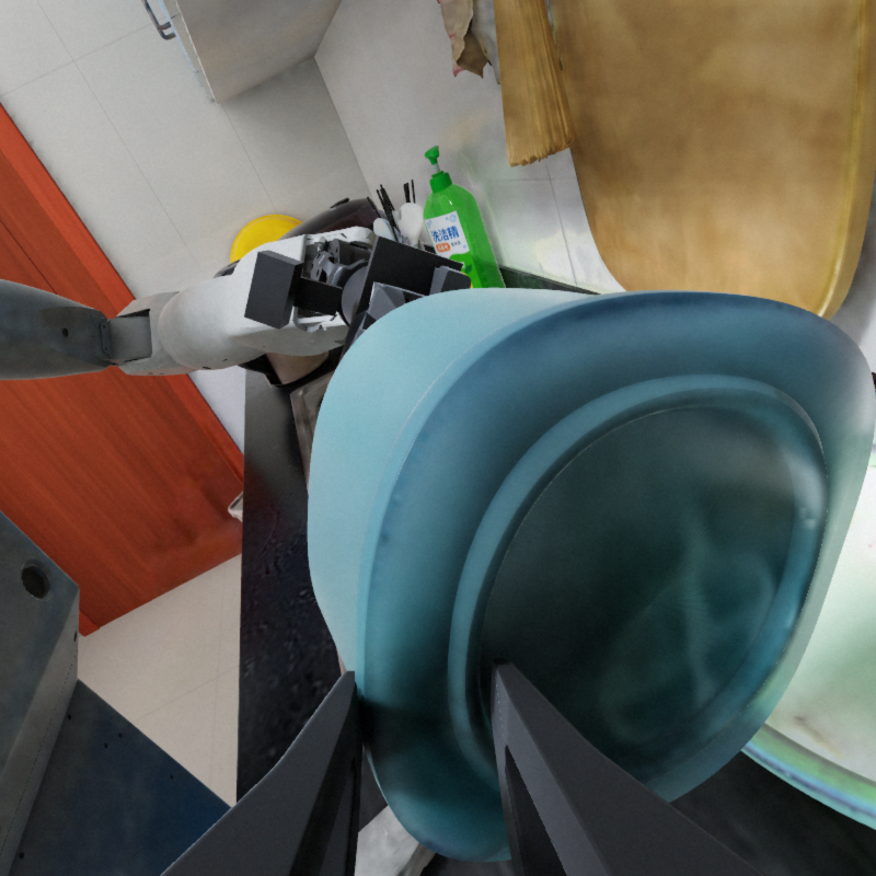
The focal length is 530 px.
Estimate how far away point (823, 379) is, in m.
0.115
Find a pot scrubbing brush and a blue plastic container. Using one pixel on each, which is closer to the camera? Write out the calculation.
Pot scrubbing brush: pixel (525, 48), depth ≈ 46.9 cm
Blue plastic container: pixel (678, 425), depth ≈ 10.6 cm
Compare the depths: 10.6 < 46.9
Closer: blue plastic container
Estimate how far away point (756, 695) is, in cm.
14.5
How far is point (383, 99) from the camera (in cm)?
115.8
